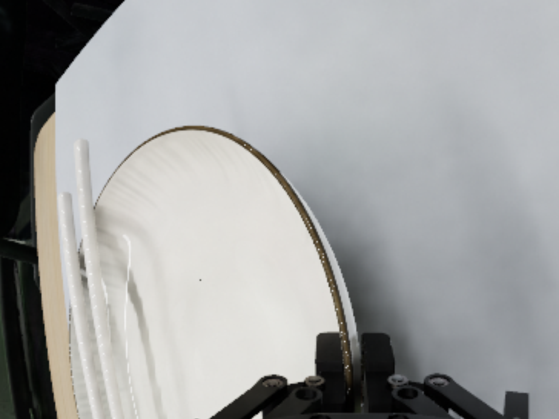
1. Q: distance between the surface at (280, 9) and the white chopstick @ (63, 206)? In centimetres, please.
15.3 cm.
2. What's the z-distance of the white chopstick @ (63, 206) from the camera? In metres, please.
0.263 m.
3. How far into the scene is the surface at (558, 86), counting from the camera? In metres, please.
0.182 m.
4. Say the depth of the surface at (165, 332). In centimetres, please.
24.1 cm.
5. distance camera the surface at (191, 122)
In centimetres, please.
33.1 cm.
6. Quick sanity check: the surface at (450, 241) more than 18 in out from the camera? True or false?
False.
